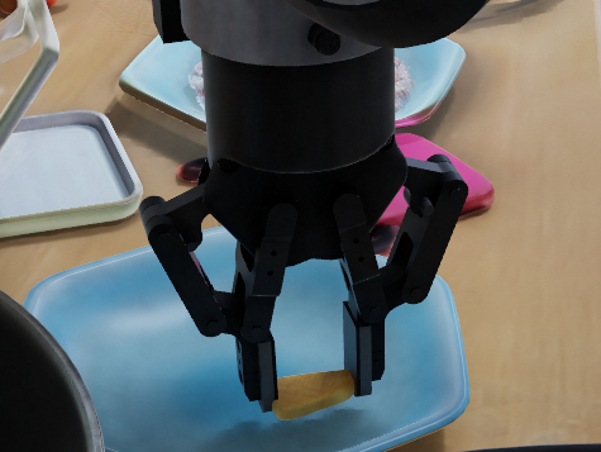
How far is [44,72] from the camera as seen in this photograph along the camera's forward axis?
2.960ft

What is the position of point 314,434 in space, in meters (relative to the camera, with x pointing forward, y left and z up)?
(0.765, -0.006, -0.090)

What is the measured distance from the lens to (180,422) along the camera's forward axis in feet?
2.541

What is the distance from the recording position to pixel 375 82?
67.0 cm

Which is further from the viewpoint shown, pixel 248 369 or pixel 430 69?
pixel 430 69

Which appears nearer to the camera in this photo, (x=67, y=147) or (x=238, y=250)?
(x=238, y=250)

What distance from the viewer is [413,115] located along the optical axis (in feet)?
3.304

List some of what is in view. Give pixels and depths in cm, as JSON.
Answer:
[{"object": "potato slice", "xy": [322, 385], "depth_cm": 76.0}]

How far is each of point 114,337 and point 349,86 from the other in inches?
8.66

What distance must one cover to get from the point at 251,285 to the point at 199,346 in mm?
117

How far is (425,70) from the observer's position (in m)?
1.086

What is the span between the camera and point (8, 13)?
3.973ft

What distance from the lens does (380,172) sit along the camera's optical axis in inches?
27.98

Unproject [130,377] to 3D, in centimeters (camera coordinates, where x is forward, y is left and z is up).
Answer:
(80.4, 7.7, -6.9)

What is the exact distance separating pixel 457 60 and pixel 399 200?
0.170 meters

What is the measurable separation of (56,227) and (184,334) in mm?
140

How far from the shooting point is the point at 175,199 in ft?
2.330

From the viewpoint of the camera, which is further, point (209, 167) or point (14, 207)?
point (14, 207)
